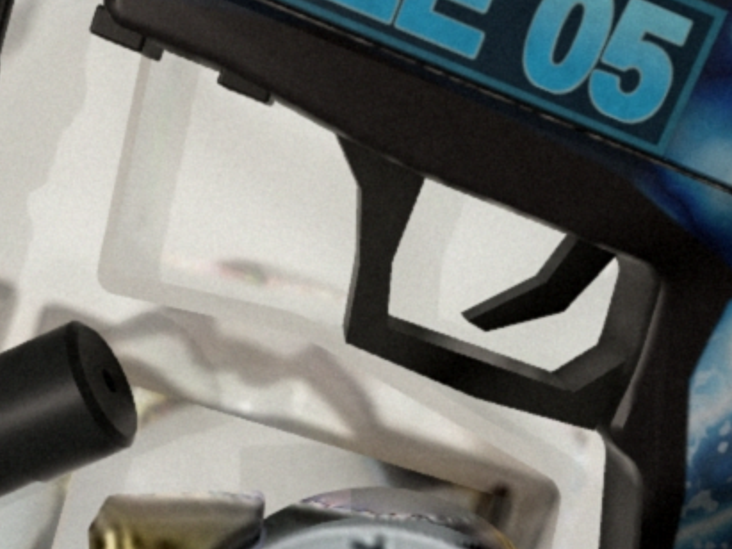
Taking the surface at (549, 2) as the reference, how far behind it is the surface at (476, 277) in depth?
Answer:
1.0 in
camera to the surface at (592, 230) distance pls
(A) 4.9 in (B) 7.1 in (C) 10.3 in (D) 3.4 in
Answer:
(A) 4.9 in
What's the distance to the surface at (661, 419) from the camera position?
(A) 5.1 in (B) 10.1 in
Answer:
(A) 5.1 in
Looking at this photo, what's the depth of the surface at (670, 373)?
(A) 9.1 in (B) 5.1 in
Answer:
(B) 5.1 in
